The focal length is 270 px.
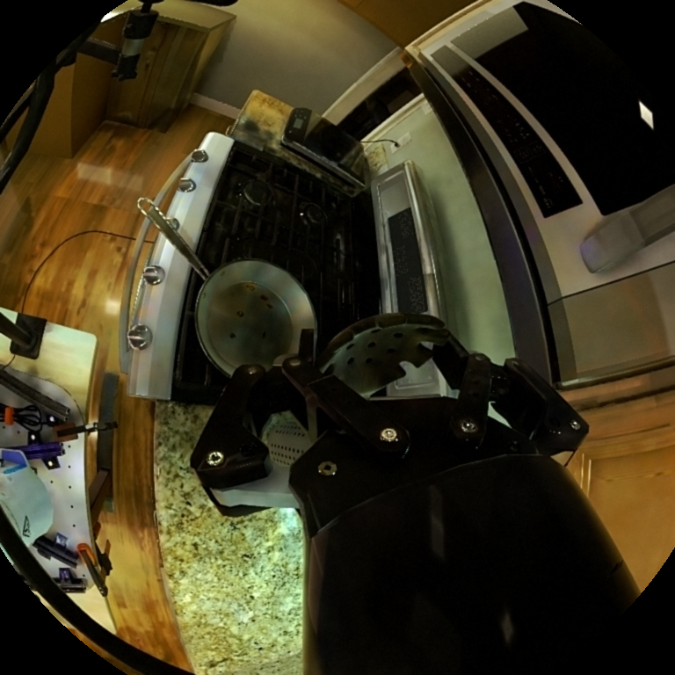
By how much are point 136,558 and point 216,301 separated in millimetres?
1423

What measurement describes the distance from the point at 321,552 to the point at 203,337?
1.590ft

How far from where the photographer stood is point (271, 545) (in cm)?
47.7

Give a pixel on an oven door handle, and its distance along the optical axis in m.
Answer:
[129,286], 0.468 m

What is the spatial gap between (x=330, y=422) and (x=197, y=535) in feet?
1.754

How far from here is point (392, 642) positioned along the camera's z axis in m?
0.019

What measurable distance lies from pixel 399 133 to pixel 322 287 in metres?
0.944

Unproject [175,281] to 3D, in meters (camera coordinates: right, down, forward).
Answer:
(-0.327, -0.113, 0.479)

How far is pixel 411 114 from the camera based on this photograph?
3.168ft

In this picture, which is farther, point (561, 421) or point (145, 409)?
point (145, 409)

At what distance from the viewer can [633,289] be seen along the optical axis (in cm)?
12.7

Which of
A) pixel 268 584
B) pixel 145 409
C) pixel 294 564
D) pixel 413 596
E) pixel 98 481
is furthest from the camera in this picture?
pixel 145 409

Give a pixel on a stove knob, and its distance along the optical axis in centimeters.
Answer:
(139, 339), 40.6 centimeters

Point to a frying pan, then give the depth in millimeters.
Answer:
(231, 316), 534 millimeters

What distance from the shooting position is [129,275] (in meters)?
0.471

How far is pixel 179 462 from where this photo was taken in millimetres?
420

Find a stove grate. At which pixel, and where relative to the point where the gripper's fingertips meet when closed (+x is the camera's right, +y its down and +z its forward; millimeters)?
[181, 356], offset (-315, 36, 284)

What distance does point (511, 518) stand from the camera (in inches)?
1.12

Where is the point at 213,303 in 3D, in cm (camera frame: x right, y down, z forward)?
(-25.2, -6.9, 51.3)

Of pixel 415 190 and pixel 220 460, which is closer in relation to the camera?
pixel 220 460

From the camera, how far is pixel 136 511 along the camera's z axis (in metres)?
0.881
